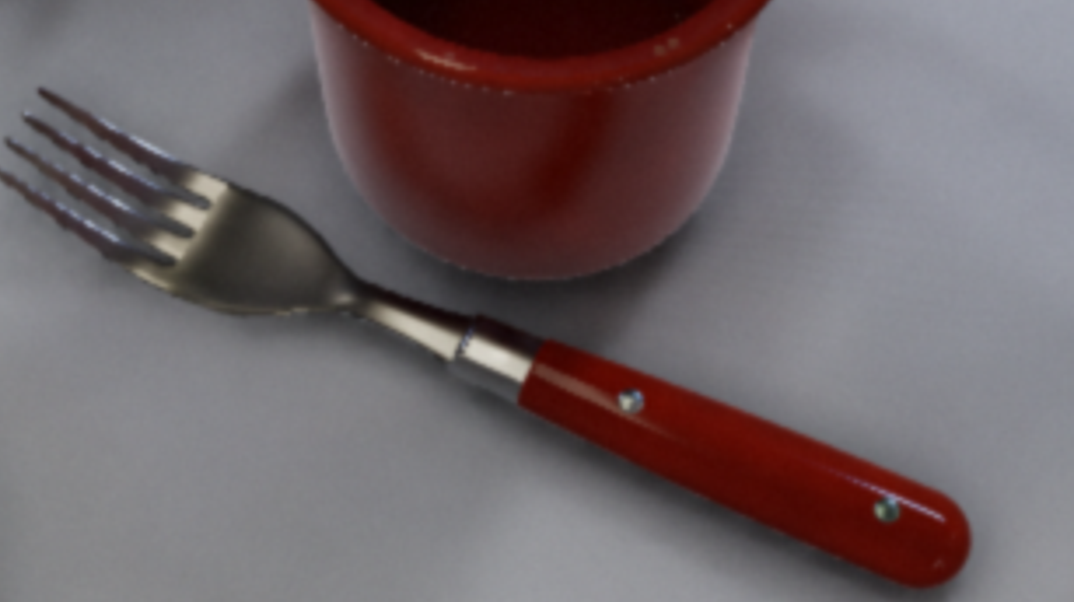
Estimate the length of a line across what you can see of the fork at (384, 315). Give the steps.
Actual span ~ 19.1 cm
Endpoints: (11, 148), (957, 573)
Span in pixels = sqrt((957 - 11)**2 + (573 - 148)**2) = 1037 px
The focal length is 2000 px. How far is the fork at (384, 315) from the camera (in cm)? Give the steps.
Distance from the camera = focal length * actual span / span in pixels = 2000 * 19.1 / 1037 = 36.8 cm
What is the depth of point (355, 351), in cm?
37.5
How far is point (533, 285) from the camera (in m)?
0.383
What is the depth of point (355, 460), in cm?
36.7
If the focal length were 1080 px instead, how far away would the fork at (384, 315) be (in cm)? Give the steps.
Distance from the camera = focal length * actual span / span in pixels = 1080 * 19.1 / 1037 = 19.9 cm
